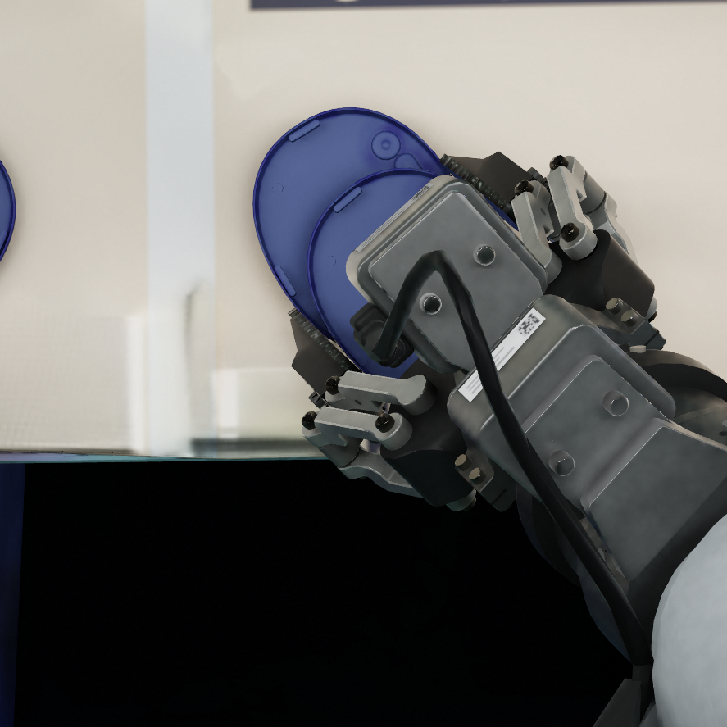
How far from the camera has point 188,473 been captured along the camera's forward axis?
182.8 cm

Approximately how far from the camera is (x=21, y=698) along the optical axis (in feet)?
5.995

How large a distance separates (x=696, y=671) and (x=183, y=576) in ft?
3.449

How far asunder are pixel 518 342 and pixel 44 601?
3.384 ft

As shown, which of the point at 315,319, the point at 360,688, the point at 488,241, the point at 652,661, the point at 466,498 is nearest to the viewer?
the point at 652,661

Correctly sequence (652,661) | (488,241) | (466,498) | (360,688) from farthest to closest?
(360,688) > (466,498) > (488,241) > (652,661)

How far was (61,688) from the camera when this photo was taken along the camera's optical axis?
1.827 metres

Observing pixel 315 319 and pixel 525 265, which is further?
pixel 315 319

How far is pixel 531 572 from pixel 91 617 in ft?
0.798

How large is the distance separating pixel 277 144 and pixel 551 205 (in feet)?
0.351

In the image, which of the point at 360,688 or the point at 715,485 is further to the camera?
the point at 360,688

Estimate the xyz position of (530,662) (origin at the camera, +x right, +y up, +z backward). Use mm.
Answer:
(91, -164, -1816)

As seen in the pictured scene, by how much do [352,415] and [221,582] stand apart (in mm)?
855

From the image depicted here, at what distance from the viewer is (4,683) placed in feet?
5.865

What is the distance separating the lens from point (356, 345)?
1.062 meters

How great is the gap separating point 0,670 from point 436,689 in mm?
238

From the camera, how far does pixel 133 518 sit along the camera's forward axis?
182.8 centimetres

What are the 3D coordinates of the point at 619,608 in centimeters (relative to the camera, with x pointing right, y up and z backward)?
(6.3, -6.0, -81.2)

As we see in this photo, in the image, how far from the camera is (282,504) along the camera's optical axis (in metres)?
1.825

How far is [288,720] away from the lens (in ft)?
5.972

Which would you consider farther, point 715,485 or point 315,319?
point 315,319

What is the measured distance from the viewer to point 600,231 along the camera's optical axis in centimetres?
96.9

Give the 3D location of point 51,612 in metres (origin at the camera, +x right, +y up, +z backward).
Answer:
(-0.172, -0.137, -1.828)
